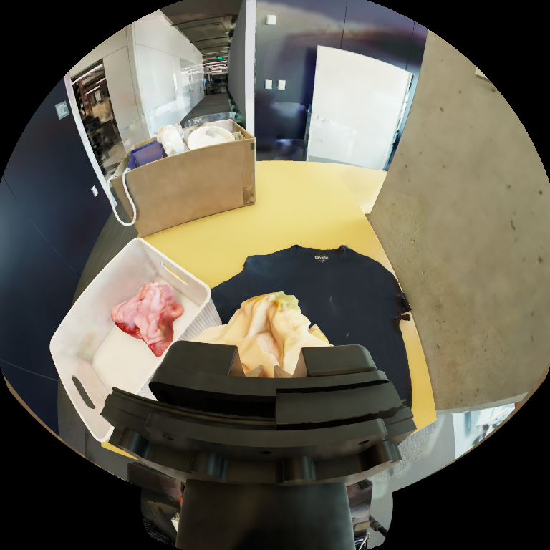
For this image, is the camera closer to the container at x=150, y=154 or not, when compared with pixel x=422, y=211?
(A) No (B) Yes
(A)

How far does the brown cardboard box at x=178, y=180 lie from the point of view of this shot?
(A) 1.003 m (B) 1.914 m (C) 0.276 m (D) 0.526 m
(D)

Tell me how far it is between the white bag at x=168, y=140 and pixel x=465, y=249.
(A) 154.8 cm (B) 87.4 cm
(B)

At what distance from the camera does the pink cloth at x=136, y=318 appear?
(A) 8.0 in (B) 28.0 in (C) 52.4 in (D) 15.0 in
(D)

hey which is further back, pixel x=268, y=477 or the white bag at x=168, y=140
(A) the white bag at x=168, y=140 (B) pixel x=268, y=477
(A)

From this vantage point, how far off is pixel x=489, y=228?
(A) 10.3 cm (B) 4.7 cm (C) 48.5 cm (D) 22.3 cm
(D)

